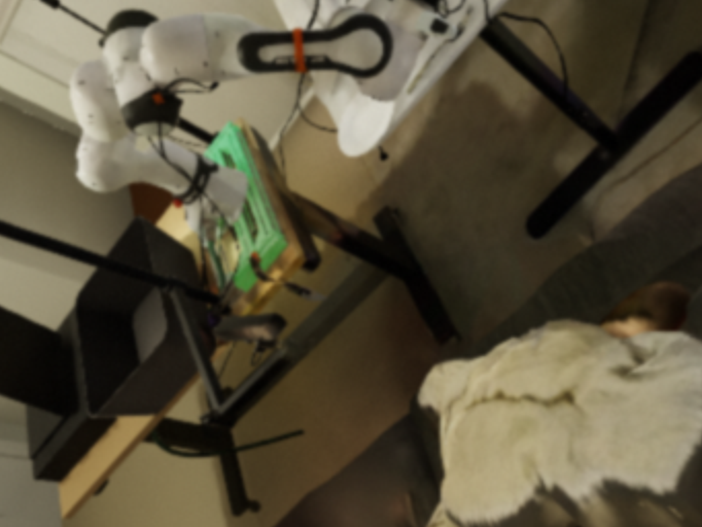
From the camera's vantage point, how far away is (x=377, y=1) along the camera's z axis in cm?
165.7

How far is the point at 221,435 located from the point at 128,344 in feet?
2.355

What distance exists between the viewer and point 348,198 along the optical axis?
2.754 m

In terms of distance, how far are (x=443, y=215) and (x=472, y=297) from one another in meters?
0.357

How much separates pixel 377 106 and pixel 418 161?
3.330ft

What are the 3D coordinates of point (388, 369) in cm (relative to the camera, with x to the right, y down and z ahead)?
(13.0, 37.1, 227.1)

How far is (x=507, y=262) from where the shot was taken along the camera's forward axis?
2.056 metres

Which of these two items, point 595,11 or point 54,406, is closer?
point 54,406

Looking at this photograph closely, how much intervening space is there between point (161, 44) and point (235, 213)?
597mm

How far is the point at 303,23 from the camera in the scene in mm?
1811

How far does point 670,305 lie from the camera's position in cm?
94.6

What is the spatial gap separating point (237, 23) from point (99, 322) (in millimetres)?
1106

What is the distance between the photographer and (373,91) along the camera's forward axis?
4.290 ft

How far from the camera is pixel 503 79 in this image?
234.2 centimetres

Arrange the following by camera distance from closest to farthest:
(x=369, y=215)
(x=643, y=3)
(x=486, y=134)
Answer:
(x=643, y=3) < (x=486, y=134) < (x=369, y=215)

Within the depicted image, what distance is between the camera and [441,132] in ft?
8.131

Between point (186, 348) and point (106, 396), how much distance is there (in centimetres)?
33.6

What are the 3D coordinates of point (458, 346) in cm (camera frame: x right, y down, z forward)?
(34.4, 26.7, 208.1)

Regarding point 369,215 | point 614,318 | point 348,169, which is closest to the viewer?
point 614,318

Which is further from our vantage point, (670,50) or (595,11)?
(595,11)

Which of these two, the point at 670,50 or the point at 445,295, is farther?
the point at 445,295

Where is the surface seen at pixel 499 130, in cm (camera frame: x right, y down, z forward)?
(49.6, -43.4, 227.4)

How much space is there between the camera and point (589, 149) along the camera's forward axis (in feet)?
6.507
